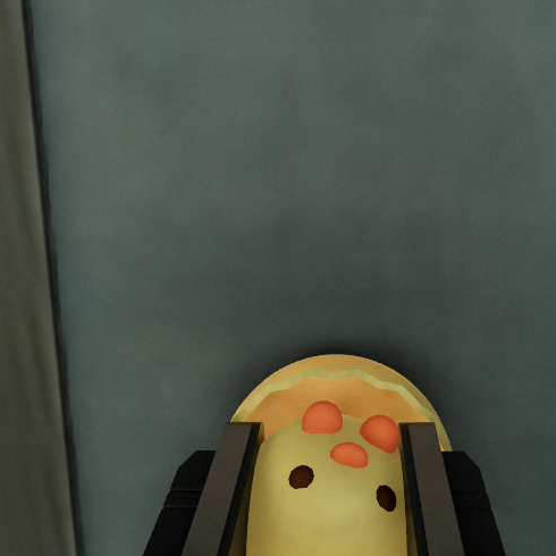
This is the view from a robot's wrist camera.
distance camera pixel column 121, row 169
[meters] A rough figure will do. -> Roughly 0.14 meters.
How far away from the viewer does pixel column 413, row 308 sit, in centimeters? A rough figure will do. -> Close to 15 centimeters.
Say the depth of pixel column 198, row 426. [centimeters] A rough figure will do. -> 16 centimeters.
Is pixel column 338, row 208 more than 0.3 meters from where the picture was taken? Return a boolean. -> False
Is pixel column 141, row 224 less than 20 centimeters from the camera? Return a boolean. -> True
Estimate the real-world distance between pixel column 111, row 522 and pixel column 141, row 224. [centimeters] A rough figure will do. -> About 7 centimeters.
